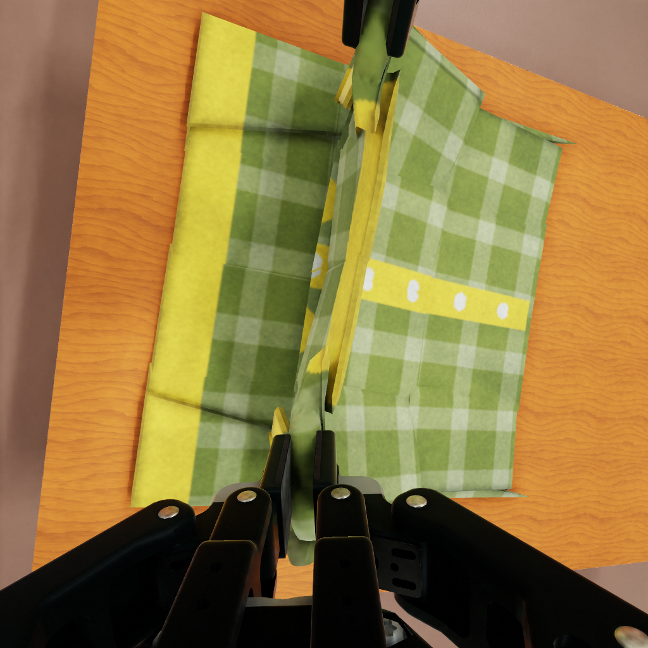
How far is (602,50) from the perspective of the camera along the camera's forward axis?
490 millimetres

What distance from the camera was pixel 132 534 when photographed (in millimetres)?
106

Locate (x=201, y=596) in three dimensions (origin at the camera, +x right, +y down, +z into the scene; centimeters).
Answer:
(-2.1, 4.8, 8.2)

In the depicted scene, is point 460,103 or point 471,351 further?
point 471,351

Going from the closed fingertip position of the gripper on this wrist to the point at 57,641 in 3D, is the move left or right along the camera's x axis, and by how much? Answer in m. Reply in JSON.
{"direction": "left", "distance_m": 0.051}

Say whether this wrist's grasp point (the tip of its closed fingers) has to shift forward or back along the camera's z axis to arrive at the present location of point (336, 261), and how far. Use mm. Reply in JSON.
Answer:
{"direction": "forward", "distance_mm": 72}

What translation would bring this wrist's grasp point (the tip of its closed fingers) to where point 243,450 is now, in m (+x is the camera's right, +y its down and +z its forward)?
(-0.037, 0.022, 0.092)

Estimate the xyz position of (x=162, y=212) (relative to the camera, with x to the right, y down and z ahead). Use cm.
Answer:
(-8.4, -5.8, 24.5)

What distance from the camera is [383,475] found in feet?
0.875

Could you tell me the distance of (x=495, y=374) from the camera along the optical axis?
1.044 ft

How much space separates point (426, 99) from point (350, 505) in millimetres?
234

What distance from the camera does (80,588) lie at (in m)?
0.094

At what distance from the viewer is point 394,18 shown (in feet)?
0.473

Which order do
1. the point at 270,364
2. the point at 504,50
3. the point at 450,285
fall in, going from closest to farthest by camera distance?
the point at 270,364, the point at 450,285, the point at 504,50

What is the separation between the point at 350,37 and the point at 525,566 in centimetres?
15.8

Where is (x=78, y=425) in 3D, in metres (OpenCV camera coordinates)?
(-0.122, 0.051, 0.235)

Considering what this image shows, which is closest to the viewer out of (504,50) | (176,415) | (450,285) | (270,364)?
(176,415)

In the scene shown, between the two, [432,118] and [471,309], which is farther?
[471,309]

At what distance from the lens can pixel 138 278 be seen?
24.2cm

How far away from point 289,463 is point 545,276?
0.269 m

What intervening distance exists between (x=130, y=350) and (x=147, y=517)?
14.5cm

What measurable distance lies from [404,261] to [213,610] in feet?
0.760

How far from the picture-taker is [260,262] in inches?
10.25

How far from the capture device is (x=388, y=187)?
0.270 meters

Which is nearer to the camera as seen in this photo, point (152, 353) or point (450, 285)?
point (152, 353)

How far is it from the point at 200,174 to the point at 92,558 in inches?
7.70

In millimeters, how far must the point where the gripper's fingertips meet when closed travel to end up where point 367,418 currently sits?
108
